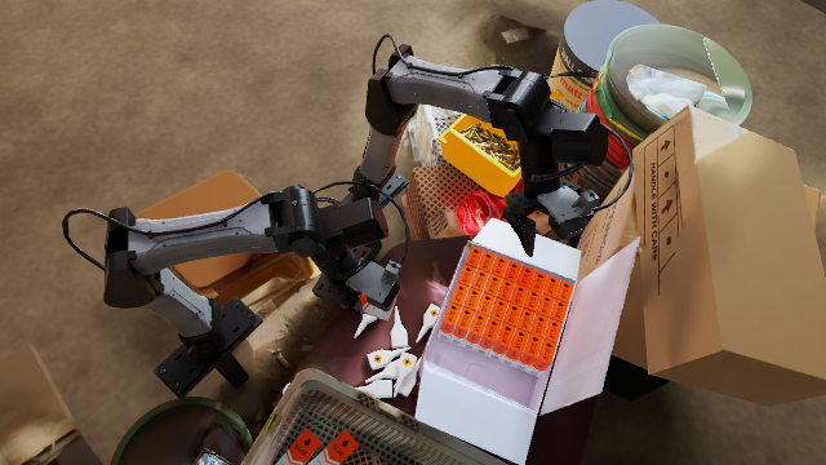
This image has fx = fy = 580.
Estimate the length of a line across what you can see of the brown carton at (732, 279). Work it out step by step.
True size ≈ 42.6 cm
Edge pixels: (722, 118), (741, 398)
Size in the image = sqrt((741 - 722)^2 + (398 - 118)^2) = 281 px
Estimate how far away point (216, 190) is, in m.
1.409
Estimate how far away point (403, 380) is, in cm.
112.2
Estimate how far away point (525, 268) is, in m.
1.040
